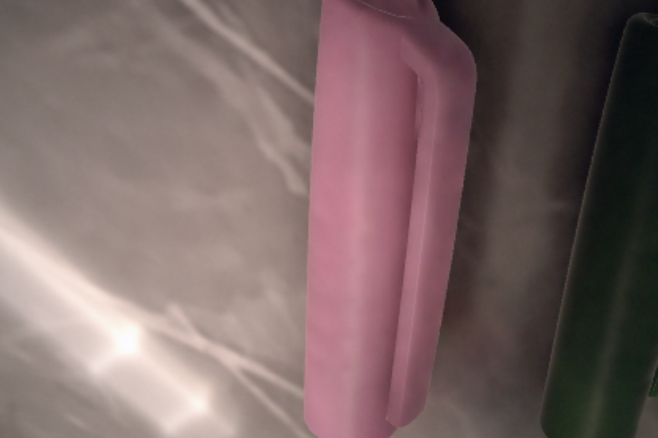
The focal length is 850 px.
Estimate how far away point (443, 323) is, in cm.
11.8
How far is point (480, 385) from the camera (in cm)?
12.4
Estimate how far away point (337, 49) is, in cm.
8.5
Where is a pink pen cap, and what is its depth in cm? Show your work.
Position in the image: (370, 331)
Opposite edges: (308, 219), (456, 228)
Size in the image = √((456 - 308)² + (228 - 219)²) = 148 px
Actual size ≈ 1.7 cm
Distance = focal length × actual size / size in the image = 850 × 1.7 / 148 = 9.8 cm
